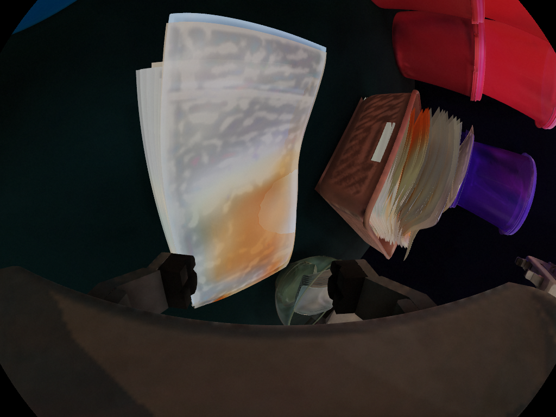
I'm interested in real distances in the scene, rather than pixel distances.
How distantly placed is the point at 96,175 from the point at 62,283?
0.094 m

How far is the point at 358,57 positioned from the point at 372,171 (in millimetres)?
189

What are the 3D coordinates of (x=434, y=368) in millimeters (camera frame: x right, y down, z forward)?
(28, 29, 25)

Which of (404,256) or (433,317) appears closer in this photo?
(433,317)

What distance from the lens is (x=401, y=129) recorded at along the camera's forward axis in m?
0.218

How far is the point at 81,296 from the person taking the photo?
1.42 inches

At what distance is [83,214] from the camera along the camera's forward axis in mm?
111

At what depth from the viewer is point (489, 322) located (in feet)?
0.100

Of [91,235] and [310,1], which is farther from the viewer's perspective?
[310,1]

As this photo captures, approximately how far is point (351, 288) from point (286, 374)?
0.054 meters

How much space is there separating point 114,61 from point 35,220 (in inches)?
4.69

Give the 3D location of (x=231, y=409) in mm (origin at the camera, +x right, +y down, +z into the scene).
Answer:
(-6, 28, 21)

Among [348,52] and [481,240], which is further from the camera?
[481,240]

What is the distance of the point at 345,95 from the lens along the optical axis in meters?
0.269

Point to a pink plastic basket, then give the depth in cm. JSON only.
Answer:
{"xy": [349, 175], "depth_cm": 25.0}

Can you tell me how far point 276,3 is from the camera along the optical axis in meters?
0.146

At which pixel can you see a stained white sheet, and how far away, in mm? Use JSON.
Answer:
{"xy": [219, 73], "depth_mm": 83}

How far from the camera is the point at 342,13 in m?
0.204

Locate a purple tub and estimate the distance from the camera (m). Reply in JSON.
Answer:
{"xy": [498, 178], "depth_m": 0.296}

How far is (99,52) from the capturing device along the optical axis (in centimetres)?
8.0
